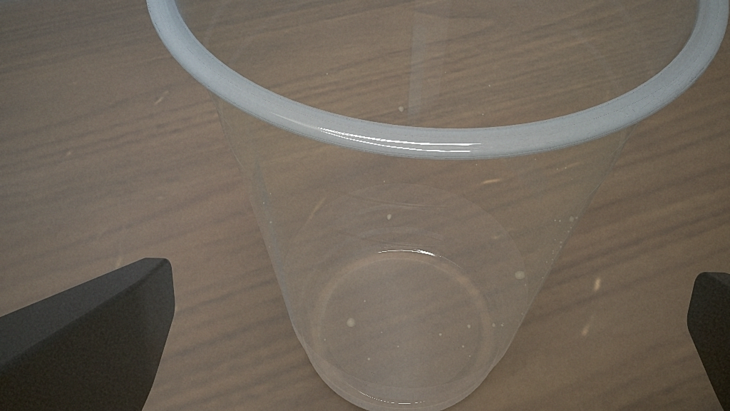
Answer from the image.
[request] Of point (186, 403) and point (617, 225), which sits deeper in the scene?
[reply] From the camera's viewpoint, the farther of point (186, 403) and point (617, 225) is point (617, 225).
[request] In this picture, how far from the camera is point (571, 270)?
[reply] Point (571, 270) is at a depth of 22.2 centimeters.
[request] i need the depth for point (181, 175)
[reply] The depth of point (181, 175) is 24.8 centimeters.
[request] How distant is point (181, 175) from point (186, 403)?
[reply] The actual distance between point (186, 403) and point (181, 175) is close to 8.9 centimeters.
